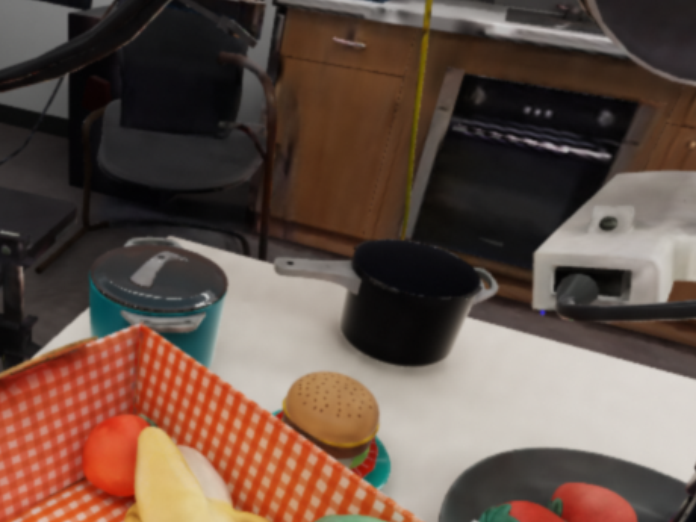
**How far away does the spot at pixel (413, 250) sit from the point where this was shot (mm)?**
702 mm

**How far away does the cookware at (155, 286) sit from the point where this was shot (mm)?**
501 mm

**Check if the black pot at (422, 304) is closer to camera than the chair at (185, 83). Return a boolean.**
true

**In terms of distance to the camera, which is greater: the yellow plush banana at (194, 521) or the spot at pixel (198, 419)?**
the spot at pixel (198, 419)

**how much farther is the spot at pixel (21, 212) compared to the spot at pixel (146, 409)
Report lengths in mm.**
247 mm

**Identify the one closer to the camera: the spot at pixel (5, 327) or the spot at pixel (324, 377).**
the spot at pixel (324, 377)

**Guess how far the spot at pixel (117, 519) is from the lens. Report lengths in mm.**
392 mm

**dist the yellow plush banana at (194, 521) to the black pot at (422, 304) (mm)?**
314 mm

